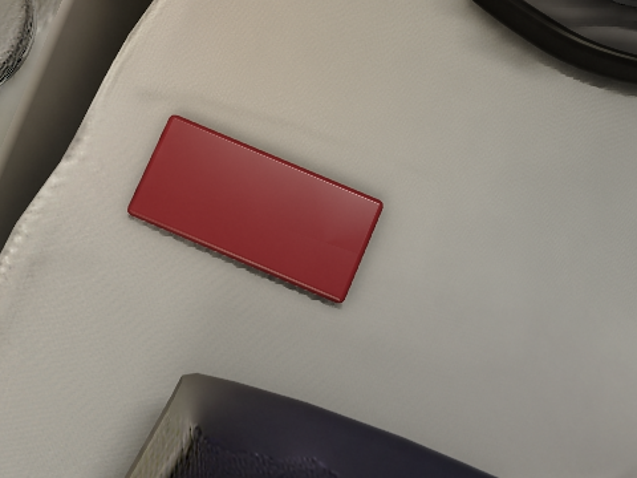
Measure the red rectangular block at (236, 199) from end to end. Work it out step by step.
Real size ≈ 14.8 cm
Edges: (148, 163), (363, 253)
Apparent size = √((363 − 148)² + (253 − 163)²) = 233 px
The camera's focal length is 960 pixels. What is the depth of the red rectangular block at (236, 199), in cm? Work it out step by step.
Depth = focal length × real size / apparent size = 960 × 14.8 / 233 = 61.0 cm
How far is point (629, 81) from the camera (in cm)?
62.9
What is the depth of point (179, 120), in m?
0.617
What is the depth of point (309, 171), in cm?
61.4
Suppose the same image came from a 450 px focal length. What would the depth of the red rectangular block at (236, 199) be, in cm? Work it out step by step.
Depth = focal length × real size / apparent size = 450 × 14.8 / 233 = 28.6 cm
